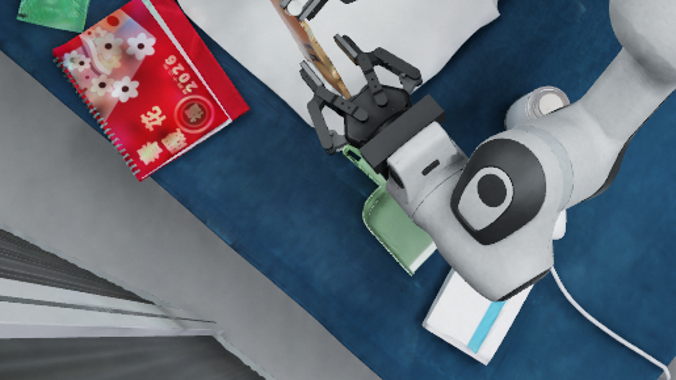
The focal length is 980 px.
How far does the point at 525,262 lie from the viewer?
952 millimetres

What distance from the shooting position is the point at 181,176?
129.2cm

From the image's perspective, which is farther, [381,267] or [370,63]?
[381,267]

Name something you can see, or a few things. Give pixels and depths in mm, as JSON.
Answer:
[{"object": "red desk calendar", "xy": [150, 79], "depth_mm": 1302}]

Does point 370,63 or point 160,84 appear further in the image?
point 160,84

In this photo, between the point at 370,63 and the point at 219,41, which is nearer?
the point at 370,63

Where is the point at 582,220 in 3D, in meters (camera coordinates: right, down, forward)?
(0.325, 0.041, 1.301)

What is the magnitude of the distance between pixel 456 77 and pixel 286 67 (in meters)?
0.228

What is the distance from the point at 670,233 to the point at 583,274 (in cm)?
13.1

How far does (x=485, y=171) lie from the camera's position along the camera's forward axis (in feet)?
3.024

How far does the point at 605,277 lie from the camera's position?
1.290 metres

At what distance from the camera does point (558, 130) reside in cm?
95.2

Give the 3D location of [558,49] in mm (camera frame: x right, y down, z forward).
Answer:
(301, -193, 1338)

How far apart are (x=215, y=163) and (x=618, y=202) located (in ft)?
1.767

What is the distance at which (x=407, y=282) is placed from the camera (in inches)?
50.46

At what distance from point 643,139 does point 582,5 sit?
8.00 inches

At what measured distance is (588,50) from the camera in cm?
133.9

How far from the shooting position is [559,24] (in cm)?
134.4
